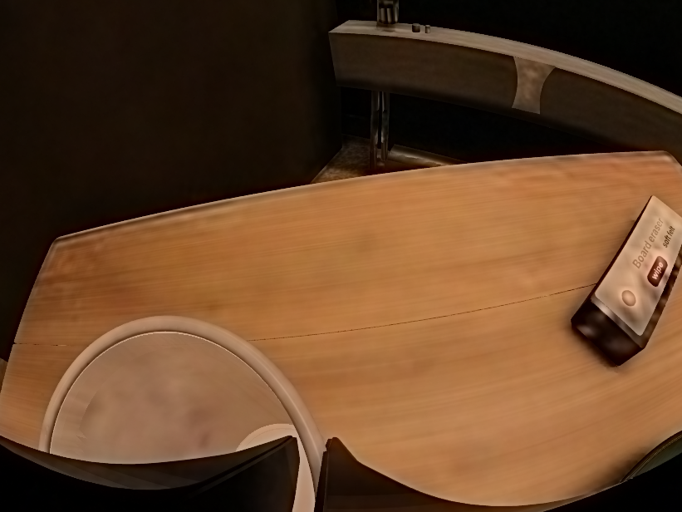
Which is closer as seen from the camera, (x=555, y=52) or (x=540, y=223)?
(x=540, y=223)

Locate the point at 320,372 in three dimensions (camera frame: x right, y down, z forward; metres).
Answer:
(-0.013, 0.074, 0.210)

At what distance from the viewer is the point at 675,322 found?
177 mm

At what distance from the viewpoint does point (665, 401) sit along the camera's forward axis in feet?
0.486

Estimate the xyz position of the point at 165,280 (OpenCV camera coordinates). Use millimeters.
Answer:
(-150, 22, 271)

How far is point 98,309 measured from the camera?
26.2 centimetres

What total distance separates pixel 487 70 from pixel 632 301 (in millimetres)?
512

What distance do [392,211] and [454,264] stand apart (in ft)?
0.230

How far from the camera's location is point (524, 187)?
0.910 ft

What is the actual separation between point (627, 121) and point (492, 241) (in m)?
0.485

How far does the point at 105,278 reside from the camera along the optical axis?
28.2 cm

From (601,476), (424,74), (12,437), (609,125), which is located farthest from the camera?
(424,74)

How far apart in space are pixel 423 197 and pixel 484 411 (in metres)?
0.178

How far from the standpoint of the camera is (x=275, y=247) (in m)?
0.275

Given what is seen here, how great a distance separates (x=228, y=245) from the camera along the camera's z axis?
0.284 meters

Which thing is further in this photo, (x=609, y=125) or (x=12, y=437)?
(x=609, y=125)

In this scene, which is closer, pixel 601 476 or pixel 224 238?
pixel 601 476

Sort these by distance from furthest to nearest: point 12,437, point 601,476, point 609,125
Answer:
point 609,125 → point 12,437 → point 601,476

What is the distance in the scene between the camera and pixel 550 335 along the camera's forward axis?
0.198 m

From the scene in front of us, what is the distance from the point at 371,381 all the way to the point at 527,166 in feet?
0.804

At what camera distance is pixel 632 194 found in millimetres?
254

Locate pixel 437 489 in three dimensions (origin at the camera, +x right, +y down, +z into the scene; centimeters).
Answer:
(5.2, 13.0, 15.8)

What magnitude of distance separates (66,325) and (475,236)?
1.236 ft
